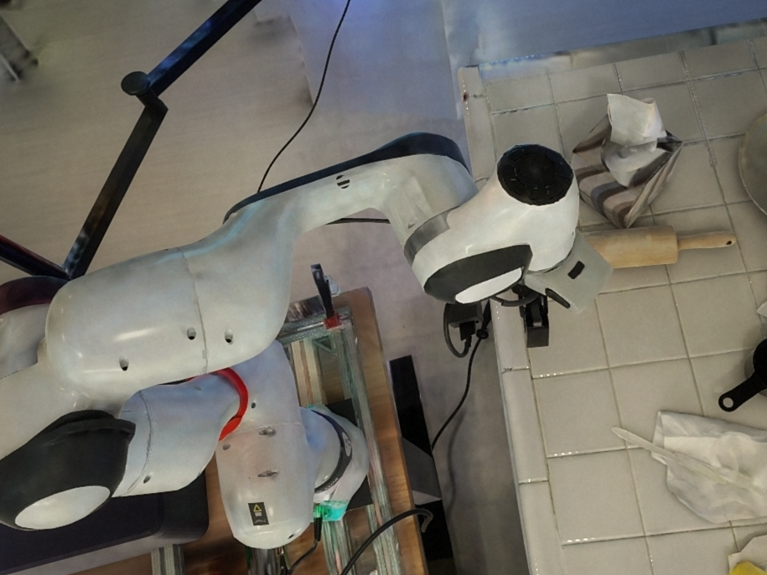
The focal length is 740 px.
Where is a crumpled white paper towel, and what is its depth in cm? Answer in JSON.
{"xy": [733, 451], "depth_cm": 98.5}
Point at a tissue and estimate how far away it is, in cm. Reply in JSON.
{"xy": [641, 126], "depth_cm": 103.6}
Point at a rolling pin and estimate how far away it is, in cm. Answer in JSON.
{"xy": [645, 250], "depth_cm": 106.8}
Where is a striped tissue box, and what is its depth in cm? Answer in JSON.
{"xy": [607, 178], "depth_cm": 104.3}
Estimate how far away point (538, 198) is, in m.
0.658
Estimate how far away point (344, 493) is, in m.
1.150
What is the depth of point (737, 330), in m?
1.057
